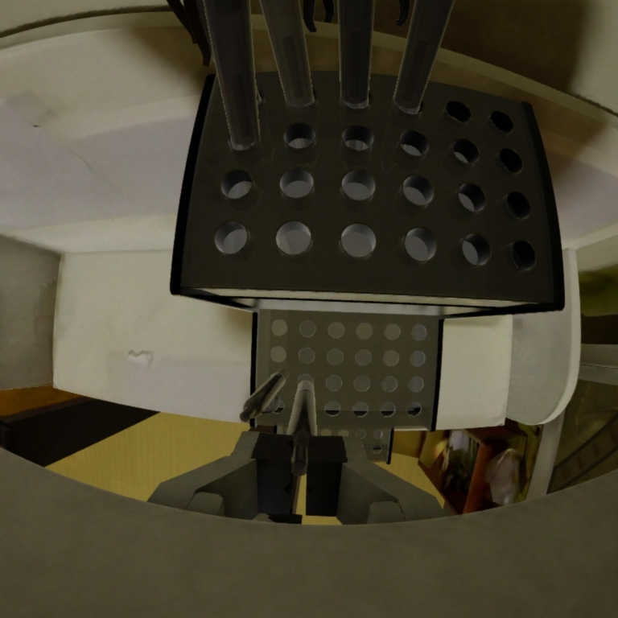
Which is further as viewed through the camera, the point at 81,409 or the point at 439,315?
the point at 81,409

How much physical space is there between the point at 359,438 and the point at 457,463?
47.77 inches

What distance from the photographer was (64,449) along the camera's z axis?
2.011 ft

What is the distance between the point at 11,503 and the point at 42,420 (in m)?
0.824

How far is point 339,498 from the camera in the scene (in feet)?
0.228

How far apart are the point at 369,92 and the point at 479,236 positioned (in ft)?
0.221

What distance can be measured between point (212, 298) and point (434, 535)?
11.6 cm

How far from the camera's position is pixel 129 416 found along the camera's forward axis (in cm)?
96.2

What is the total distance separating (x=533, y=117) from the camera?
95 millimetres

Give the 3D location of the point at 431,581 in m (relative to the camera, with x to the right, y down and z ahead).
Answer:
(0.014, 0.031, 0.025)

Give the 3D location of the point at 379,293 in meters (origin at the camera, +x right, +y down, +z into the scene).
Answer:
(0.022, -0.005, 0.096)

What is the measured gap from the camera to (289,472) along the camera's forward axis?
0.070 metres

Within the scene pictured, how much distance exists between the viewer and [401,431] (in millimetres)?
1063

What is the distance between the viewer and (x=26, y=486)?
0.031 metres

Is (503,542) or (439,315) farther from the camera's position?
(439,315)

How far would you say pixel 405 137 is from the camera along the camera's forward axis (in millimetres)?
104

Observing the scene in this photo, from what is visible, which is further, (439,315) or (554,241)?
(439,315)
